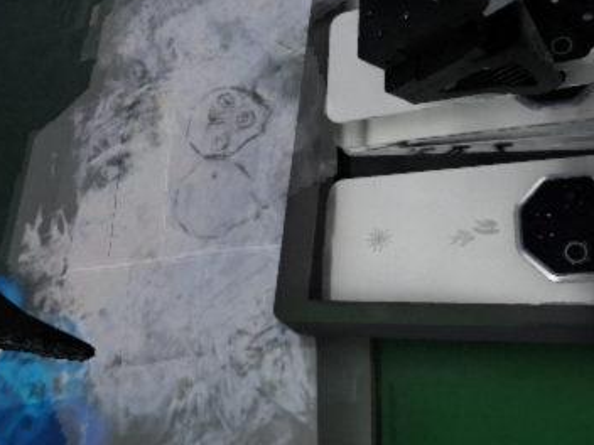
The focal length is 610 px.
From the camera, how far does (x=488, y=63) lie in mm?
234

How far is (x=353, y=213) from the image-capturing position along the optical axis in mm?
344

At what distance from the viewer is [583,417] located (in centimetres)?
30.8

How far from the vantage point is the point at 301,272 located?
32.2 centimetres

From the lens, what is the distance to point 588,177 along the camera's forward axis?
0.291m

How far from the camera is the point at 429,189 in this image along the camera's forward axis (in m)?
0.329

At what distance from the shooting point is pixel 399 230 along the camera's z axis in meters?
0.329

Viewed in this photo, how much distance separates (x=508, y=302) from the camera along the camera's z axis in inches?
11.51

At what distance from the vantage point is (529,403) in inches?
12.50
